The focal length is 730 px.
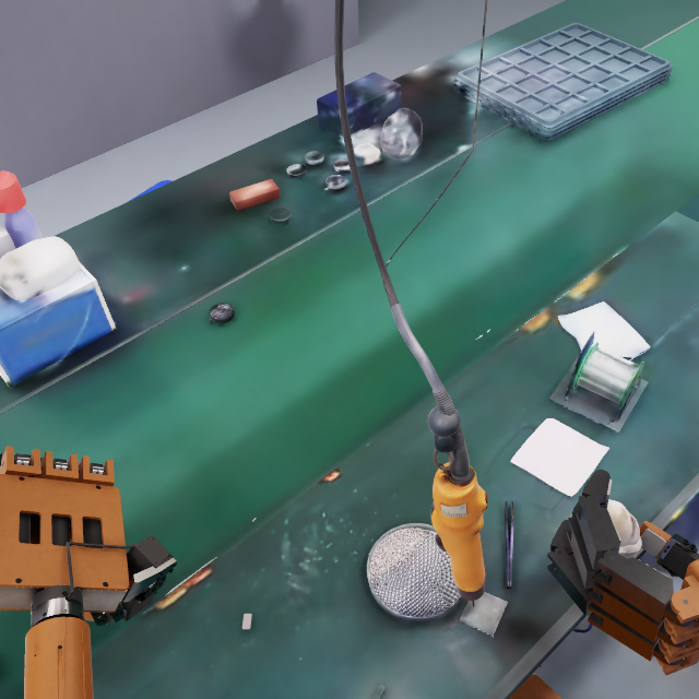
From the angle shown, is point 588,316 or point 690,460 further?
point 588,316

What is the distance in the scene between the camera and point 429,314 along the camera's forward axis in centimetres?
111.6

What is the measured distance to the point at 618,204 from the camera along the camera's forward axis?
1.278 metres

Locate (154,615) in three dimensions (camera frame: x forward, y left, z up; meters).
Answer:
(0.813, 0.218, -0.297)

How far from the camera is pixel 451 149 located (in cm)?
141.8

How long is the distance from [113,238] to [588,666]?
1.237 metres

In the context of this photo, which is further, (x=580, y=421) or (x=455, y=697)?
(x=580, y=421)

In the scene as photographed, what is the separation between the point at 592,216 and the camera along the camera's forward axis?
4.128ft

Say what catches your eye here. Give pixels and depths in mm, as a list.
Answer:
- small square sheet (480, 615): 794 mm
- round grey screw tray (413, 601): 803 mm
- trays (613, 71): 1519 mm
- white paper sheet (556, 464): 920 mm

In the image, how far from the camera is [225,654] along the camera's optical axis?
780mm

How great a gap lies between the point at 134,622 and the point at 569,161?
1.088m

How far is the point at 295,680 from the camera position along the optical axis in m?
0.758

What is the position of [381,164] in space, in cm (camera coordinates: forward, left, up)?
(139.4, -6.2, 35.5)

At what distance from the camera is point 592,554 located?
0.674 meters

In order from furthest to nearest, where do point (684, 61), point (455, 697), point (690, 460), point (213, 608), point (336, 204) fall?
1. point (684, 61)
2. point (336, 204)
3. point (690, 460)
4. point (213, 608)
5. point (455, 697)

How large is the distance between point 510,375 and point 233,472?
406mm

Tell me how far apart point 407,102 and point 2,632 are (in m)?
1.231

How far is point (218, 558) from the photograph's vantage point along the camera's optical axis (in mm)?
856
